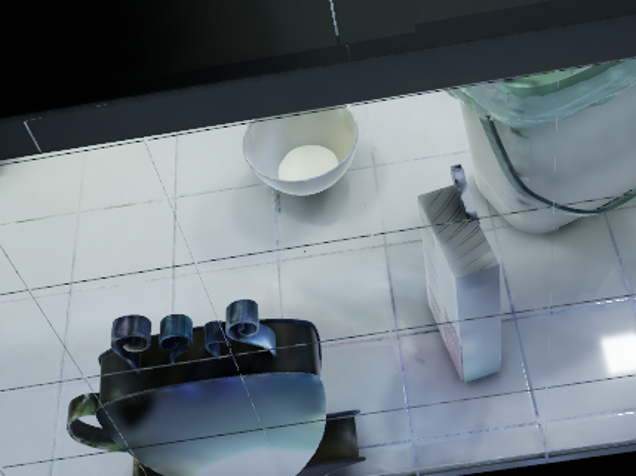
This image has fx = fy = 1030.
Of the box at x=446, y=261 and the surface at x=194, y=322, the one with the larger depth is the surface at x=194, y=322.
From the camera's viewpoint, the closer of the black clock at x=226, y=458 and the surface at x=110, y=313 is the black clock at x=226, y=458.
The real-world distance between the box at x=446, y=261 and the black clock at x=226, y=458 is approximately 246mm.
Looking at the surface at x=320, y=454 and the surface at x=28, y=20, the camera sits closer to the surface at x=28, y=20.
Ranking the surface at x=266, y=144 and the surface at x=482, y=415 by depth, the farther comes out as the surface at x=266, y=144.
